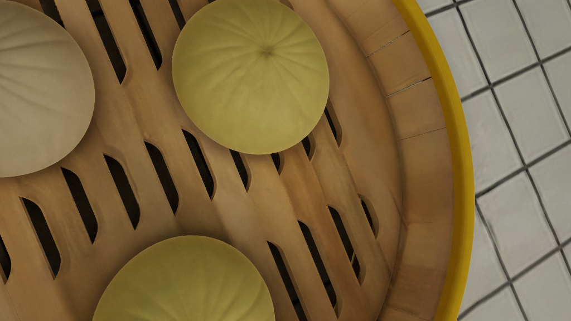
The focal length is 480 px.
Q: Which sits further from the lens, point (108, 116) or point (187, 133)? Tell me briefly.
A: Point (187, 133), I'd say.
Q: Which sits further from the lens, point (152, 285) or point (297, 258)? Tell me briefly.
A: Point (297, 258), I'd say.
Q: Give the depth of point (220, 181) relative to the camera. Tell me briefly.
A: About 173 mm.
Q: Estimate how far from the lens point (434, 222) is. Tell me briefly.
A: Close to 177 mm.
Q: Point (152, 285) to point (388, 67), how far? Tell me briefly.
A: approx 121 mm
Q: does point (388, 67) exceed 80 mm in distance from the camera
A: Yes
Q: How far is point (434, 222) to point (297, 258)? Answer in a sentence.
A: My estimate is 53 mm.
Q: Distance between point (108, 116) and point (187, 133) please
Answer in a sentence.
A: The distance is about 41 mm.
